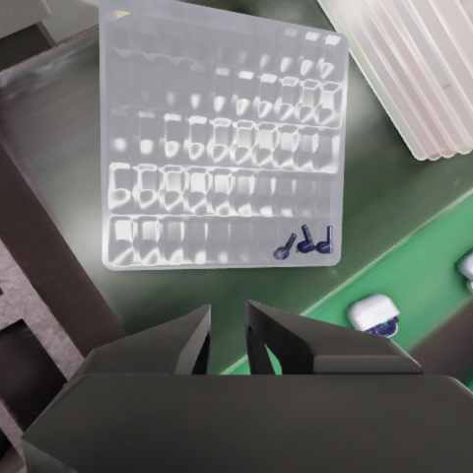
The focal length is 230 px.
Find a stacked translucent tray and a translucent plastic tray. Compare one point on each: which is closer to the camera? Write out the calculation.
Stacked translucent tray: at (456, 66), depth ~ 21.5 cm
Translucent plastic tray: at (224, 113), depth ~ 24.5 cm
Depths: 21.5 < 24.5
Closer to the camera: stacked translucent tray
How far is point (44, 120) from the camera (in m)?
0.217
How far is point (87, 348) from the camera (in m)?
0.169
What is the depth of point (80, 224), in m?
0.227
